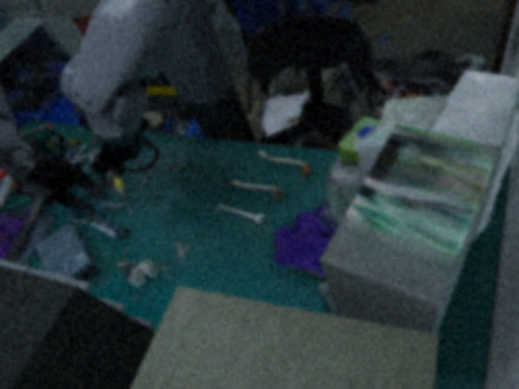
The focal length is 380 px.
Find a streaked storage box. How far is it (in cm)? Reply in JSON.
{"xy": [423, 208], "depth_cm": 45.3}
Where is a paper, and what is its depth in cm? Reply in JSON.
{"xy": [283, 110], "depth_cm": 158.1}
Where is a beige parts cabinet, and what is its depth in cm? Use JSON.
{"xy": [338, 365], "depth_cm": 39.8}
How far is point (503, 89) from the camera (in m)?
0.550
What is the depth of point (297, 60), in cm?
147.0
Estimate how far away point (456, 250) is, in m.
0.417
